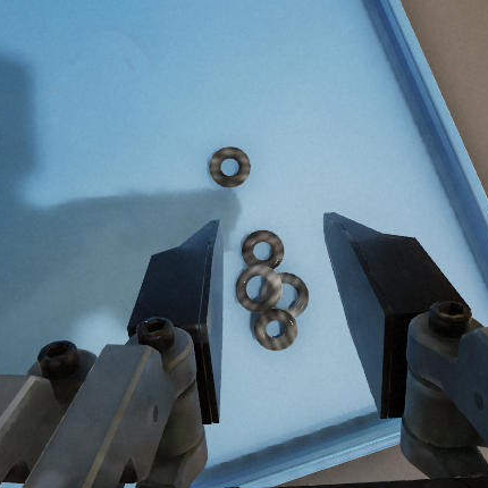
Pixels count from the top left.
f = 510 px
Determine whether the metal ring at column 217, row 178 is within 3 centimeters of the end-effector fingertips.
No
I want to touch the surface at column 259, row 84. How should I move, in my own frame? Use cm.
Left: 0.2 centimeters, up: 2.7 centimeters and forward: 6.6 centimeters
To get the tool pointing straight at the surface at column 95, row 43, which way do I go and by how much? Use cm.
Left: 6.2 centimeters and up: 4.0 centimeters
